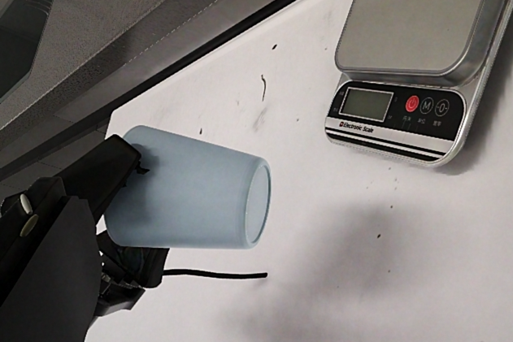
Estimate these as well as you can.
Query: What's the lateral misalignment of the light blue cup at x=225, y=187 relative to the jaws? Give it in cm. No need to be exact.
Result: 5 cm left
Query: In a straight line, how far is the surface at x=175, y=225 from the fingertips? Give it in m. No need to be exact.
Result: 0.25 m
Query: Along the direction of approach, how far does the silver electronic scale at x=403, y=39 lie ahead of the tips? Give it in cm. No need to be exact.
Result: 30 cm
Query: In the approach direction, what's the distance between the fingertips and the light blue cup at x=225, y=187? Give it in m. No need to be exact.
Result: 0.17 m
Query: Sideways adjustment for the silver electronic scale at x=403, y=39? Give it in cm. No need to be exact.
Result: 6 cm right
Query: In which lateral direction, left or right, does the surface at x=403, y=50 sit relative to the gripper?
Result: Right
